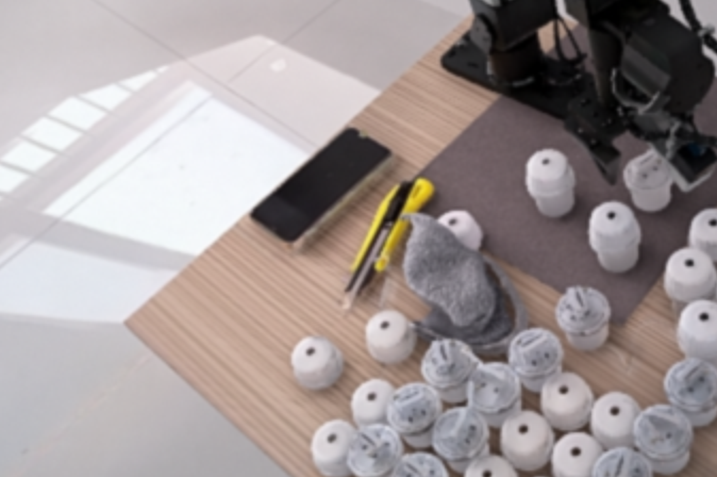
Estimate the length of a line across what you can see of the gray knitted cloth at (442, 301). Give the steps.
Physical size ≈ 10.4 cm
Endpoints: (419, 335), (478, 251)
Size in the image = sqrt((478 - 419)^2 + (335 - 251)^2) = 103 px
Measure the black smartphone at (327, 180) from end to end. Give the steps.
Physical size ≈ 16.1 cm
Endpoints: (269, 234), (374, 139)
Size in the image = sqrt((374 - 269)^2 + (234 - 139)^2) = 142 px
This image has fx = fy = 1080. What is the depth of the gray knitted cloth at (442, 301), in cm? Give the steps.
Distance = focal length * physical size / size in the image = 1080 * 10.4 / 103 = 109.0 cm
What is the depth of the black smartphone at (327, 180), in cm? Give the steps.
Distance = focal length * physical size / size in the image = 1080 * 16.1 / 142 = 122.5 cm
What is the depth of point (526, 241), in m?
1.116
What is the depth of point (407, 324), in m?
1.043
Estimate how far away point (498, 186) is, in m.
1.175
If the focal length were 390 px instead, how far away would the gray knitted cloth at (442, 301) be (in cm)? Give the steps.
Distance = focal length * physical size / size in the image = 390 * 10.4 / 103 = 39.4 cm
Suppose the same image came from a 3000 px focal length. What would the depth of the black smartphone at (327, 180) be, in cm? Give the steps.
Distance = focal length * physical size / size in the image = 3000 * 16.1 / 142 = 340.1 cm
